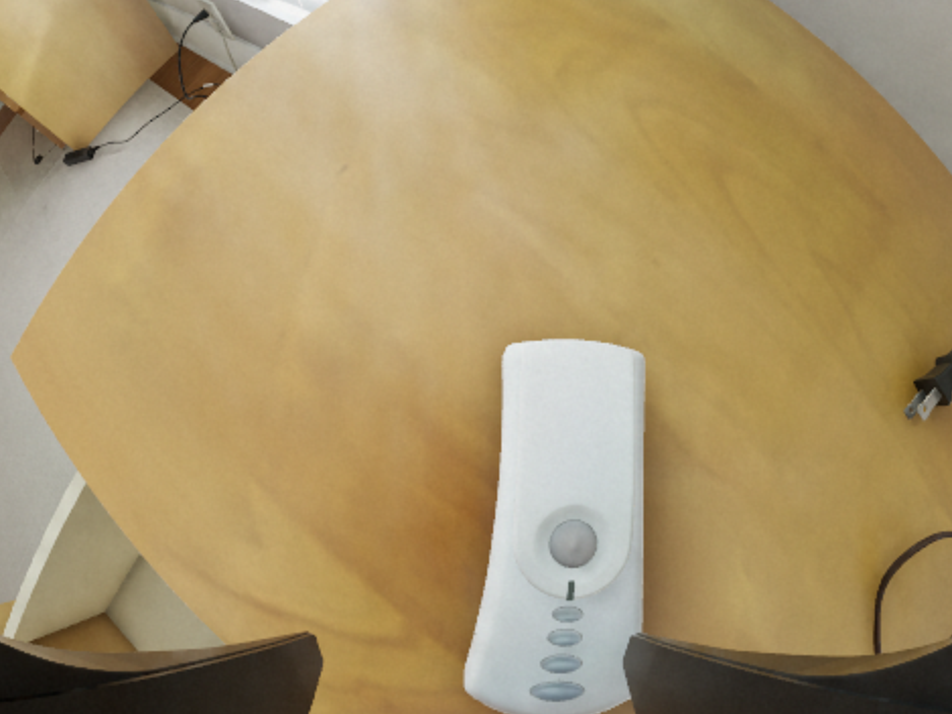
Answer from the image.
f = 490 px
three-part end effector move to the white remote control seen at column 585, row 491 (millimeters)	right by 33, up by 16 and forward by 47
fingertip distance (the black power cord seen at column 944, row 384) (millimeters)	241
the spot at pixel column 256, row 220 horizontal offset from tool tip (millimeters)	left by 93
gripper-frame offset to the spot at pixel column 128, row 207 (millimeters)	left by 171, up by 112 and forward by 136
the spot at pixel column 311, row 583 distance (gripper tips) (millimeters)	92
